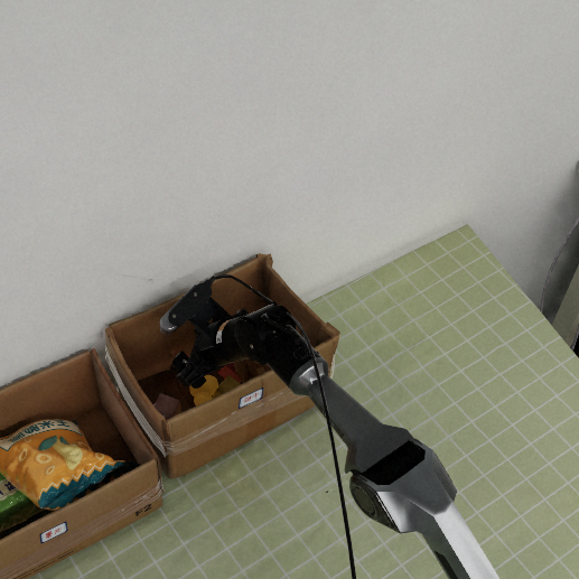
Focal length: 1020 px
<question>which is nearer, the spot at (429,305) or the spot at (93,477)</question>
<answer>The spot at (93,477).</answer>
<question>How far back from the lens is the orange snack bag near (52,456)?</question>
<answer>1.34 metres.</answer>
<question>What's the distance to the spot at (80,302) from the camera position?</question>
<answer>1.39 metres.</answer>
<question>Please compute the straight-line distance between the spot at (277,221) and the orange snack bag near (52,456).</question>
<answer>0.47 metres.</answer>
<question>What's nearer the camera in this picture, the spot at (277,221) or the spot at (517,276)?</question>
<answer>The spot at (277,221).</answer>
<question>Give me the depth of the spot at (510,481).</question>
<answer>1.53 metres.</answer>
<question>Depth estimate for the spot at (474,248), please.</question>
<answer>1.80 metres.</answer>
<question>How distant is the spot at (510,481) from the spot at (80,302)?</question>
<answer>0.69 metres.</answer>
